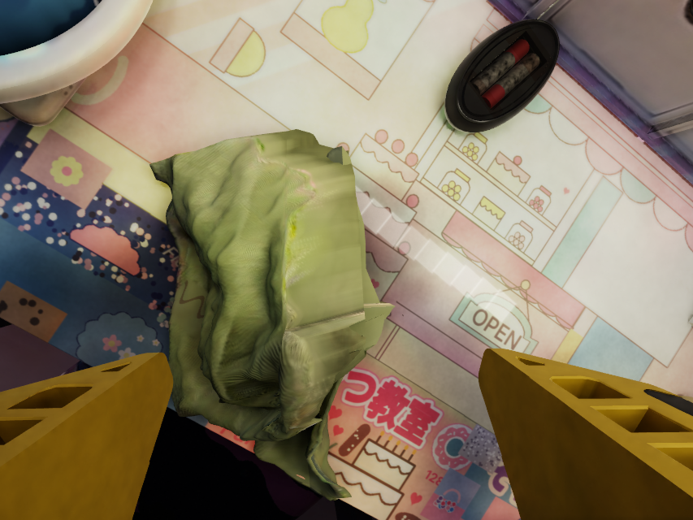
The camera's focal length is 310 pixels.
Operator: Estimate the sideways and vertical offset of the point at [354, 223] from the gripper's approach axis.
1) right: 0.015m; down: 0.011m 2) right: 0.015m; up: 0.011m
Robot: 2)
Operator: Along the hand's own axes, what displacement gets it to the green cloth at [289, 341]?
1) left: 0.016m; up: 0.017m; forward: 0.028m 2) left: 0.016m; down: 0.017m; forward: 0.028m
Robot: 2)
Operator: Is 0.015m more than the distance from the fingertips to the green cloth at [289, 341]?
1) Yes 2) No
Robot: 2)
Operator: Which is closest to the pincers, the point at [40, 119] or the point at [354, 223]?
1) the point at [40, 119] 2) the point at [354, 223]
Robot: 2)
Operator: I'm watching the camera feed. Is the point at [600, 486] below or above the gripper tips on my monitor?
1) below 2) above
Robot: 1)
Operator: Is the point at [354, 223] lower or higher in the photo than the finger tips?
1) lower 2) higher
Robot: 2)
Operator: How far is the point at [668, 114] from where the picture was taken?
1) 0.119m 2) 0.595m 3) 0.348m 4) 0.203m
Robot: 4)
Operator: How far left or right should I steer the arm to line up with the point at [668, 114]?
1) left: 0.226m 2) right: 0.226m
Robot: 2)
